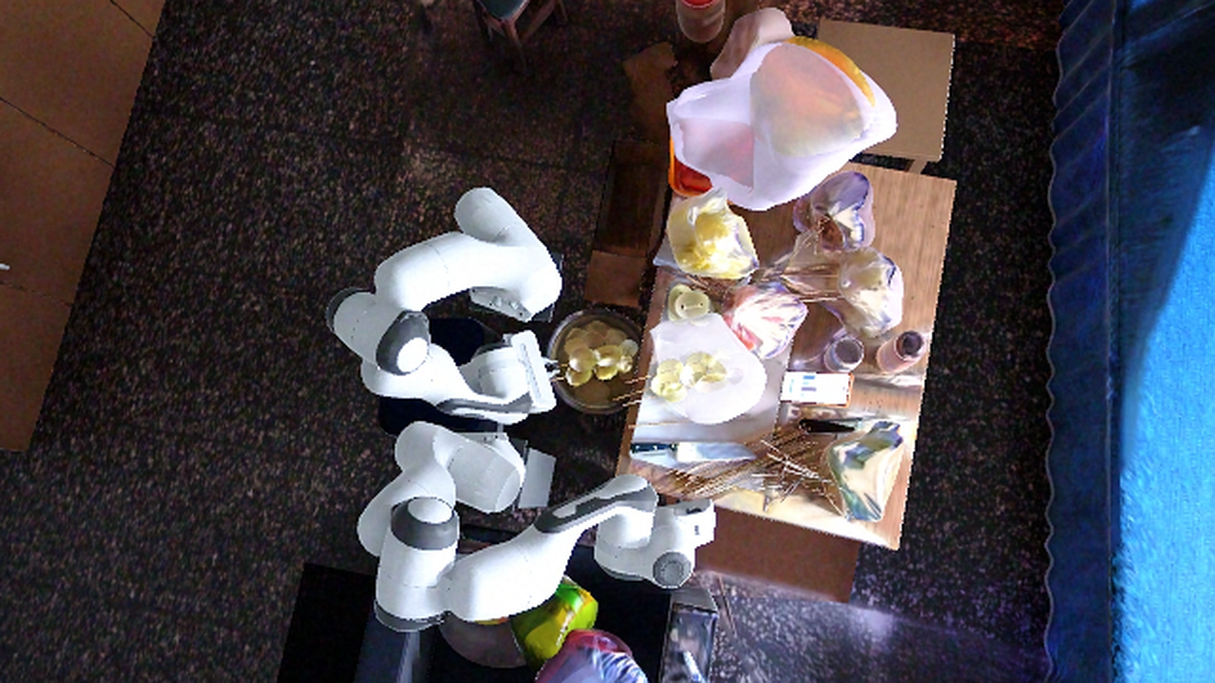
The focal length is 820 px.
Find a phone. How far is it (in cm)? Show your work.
Location: (805, 387)
Edge pixels: (782, 385), (852, 390)
Size in the image = √((852 - 782)² + (390 - 385)²) = 70 px
True size ≈ 16.6 cm
Distance = focal length · true size / size in the image = 820 · 16.6 / 70 = 194.5 cm
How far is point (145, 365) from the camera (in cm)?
249.9
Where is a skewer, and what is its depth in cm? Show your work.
Location: (598, 355)
Edge pixels: (569, 361), (637, 350)
Size in the image = √((637 - 569)² + (361 - 350)²) = 69 px
True size ≈ 18.3 cm
Distance = focal length · true size / size in the image = 820 · 18.3 / 69 = 217.5 cm
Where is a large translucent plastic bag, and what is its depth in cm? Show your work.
Location: (760, 126)
Edge pixels: (696, 170), (861, 72)
Size in the image = √((861 - 696)² + (170 - 72)²) = 192 px
True size ≈ 43.0 cm
Distance = focal length · true size / size in the image = 820 · 43.0 / 192 = 183.6 cm
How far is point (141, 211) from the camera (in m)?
2.60
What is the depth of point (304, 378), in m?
2.45
